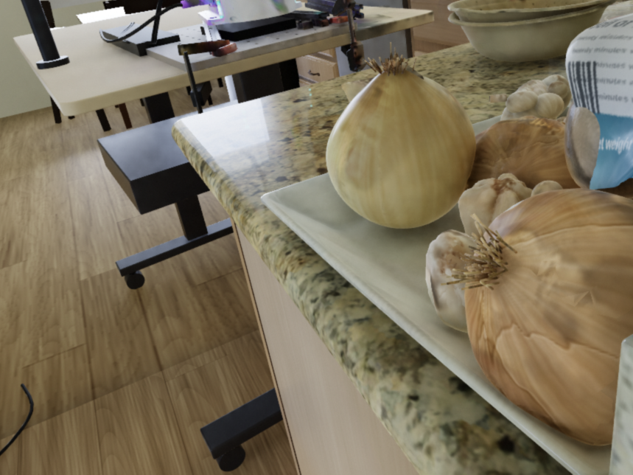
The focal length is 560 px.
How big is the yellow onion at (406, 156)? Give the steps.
Physical size ≈ 9.5 cm
Opposite edges: (346, 96), (455, 205)
Size in pixels = √((455 - 346)² + (205 - 96)²) = 154 px
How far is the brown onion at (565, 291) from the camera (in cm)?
19.1
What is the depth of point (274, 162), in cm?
50.8
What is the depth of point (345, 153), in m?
0.32
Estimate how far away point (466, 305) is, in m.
0.21
